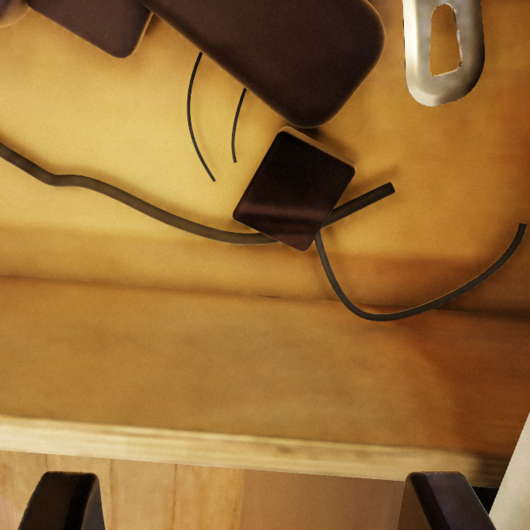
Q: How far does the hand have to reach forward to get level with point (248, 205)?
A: About 5.6 inches
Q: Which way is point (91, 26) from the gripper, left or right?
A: Left
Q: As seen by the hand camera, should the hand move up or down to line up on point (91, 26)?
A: Up
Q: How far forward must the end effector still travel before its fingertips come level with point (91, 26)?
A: About 5.3 inches
